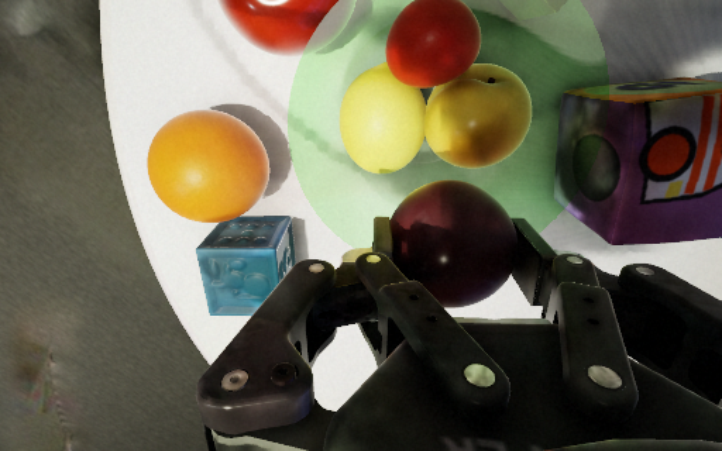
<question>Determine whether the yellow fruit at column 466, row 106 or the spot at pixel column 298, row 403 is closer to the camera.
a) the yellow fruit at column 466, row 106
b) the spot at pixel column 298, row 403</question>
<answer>b</answer>
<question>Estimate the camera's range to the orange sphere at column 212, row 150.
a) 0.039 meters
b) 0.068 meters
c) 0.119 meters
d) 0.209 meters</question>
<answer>d</answer>
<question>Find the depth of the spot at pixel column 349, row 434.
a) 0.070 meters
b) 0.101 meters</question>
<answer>a</answer>
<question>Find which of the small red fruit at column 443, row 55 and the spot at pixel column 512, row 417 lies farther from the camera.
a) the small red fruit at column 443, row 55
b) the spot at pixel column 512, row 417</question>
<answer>a</answer>
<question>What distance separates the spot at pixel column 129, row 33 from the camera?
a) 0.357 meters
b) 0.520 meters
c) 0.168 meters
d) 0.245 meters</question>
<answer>d</answer>
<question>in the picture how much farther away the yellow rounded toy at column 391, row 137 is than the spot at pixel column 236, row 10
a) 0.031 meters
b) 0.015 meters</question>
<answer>a</answer>
